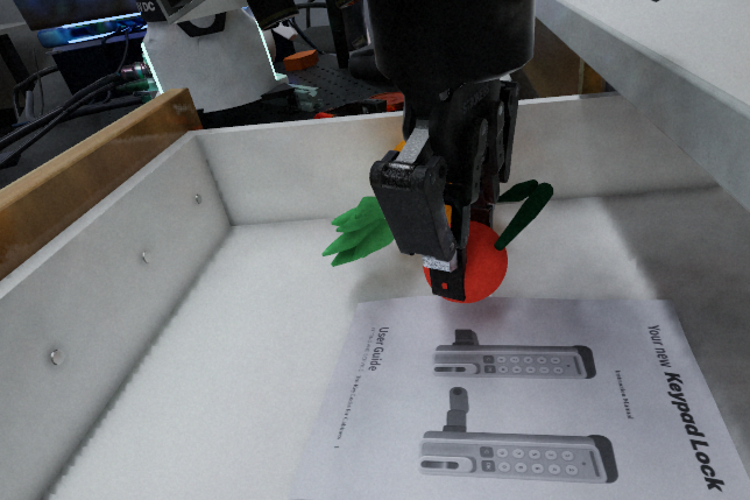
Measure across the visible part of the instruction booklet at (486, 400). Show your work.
True size ≈ 21.4 cm
Opposite edges: (326, 390), (720, 415)
Size in the image = sqrt((720 - 326)^2 + (415 - 390)^2) = 395 px
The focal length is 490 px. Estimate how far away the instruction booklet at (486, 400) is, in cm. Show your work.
Depth = focal length * true size / size in the image = 490 * 21.4 / 395 = 26.5 cm
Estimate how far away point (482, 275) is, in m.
0.284
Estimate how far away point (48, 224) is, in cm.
28.9
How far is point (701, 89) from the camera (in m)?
0.191
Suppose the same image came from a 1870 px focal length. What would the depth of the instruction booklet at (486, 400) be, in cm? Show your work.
Depth = focal length * true size / size in the image = 1870 * 21.4 / 395 = 101.3 cm
